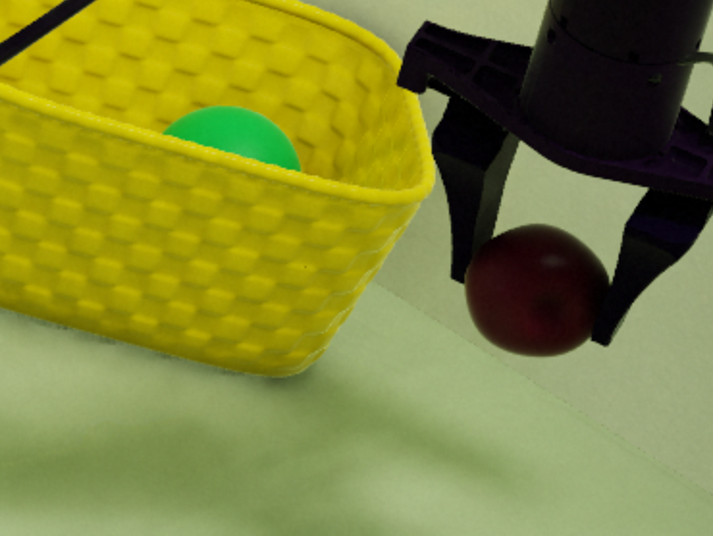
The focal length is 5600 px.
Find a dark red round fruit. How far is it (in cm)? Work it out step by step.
Pixel: (565, 286)
Edges: (509, 352), (558, 227)
Span in pixels = sqrt((558 - 509)^2 + (352 - 227)^2) = 134 px
True span: about 5.0 cm
Depth = focal length * true span / span in pixels = 5600 * 5.0 / 134 = 209.0 cm
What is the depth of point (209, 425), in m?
2.243
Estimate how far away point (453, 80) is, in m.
2.041
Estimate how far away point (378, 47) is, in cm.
237.9
